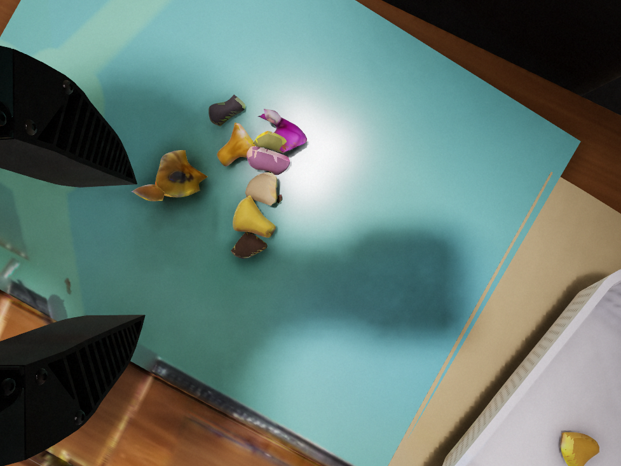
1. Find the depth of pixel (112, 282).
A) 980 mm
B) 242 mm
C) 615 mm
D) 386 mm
B
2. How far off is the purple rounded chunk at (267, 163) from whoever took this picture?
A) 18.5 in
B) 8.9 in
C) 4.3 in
B
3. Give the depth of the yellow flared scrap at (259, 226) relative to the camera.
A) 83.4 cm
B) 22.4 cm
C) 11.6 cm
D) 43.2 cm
B
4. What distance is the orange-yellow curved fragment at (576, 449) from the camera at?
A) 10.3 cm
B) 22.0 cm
B
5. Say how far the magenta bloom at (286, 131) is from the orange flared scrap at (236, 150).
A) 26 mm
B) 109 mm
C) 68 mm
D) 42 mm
A
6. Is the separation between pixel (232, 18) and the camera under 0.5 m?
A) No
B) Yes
B
